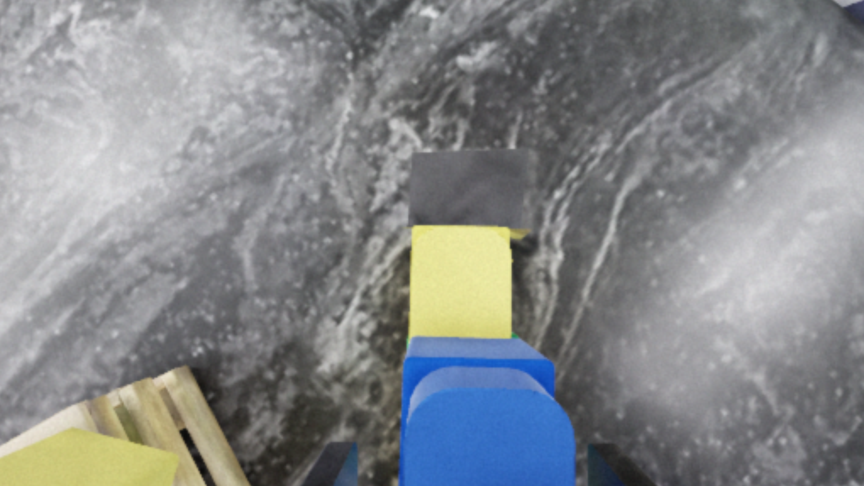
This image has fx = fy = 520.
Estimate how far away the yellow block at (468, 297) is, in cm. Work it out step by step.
Actual size ≈ 3.0 cm
Edge pixels: (468, 227), (468, 336)
Size in pixels = 336 − 227 = 109 px
Depth = focal length × actual size / size in pixels = 520 × 3.0 / 109 = 14.3 cm
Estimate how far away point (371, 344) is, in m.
0.200
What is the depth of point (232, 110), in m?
0.210
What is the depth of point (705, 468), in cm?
19.5
